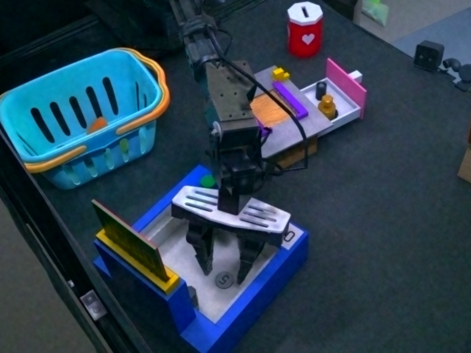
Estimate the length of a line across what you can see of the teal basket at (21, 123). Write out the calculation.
Actual span: about 19.3 cm
Endpoints: (66, 65), (114, 169)
Apparent span = sqrt((114 - 66)^2 + (169 - 65)^2) = 115 px
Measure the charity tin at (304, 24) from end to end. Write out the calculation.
Actual span: about 10.7 cm
Endpoints: (304, 2), (304, 57)
Apparent span = 57 - 2 = 55 px
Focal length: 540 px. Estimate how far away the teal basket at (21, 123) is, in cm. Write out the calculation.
Distance = focal length * actual span / apparent span = 540 * 19.3 / 115 = 90.6 cm
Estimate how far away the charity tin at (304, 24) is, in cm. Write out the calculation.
Distance = focal length * actual span / apparent span = 540 * 10.7 / 55 = 105.1 cm
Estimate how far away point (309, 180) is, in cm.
89.3
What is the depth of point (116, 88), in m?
0.977
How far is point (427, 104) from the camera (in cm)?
98.9
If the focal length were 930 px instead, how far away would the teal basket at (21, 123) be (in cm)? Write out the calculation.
Distance = focal length * actual span / apparent span = 930 * 19.3 / 115 = 156.1 cm
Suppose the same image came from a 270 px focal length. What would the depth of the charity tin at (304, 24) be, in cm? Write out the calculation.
Distance = focal length * actual span / apparent span = 270 * 10.7 / 55 = 52.5 cm
